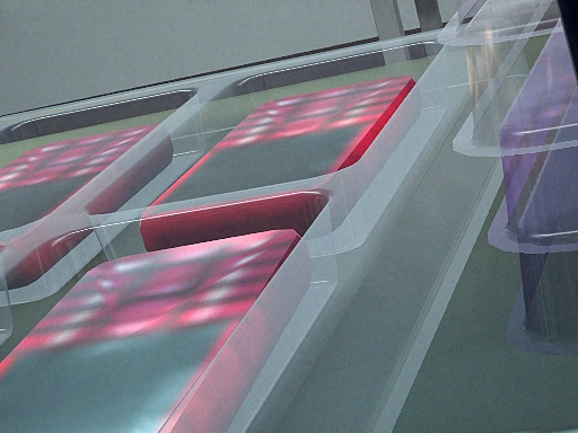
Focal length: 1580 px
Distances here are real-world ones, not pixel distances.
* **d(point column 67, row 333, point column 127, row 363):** 30 mm.
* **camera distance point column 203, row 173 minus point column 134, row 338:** 117 mm.
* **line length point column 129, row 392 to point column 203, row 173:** 149 mm.
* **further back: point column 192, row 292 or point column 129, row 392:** Point column 192, row 292.
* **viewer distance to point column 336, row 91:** 468 mm.
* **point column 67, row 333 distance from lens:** 308 mm.
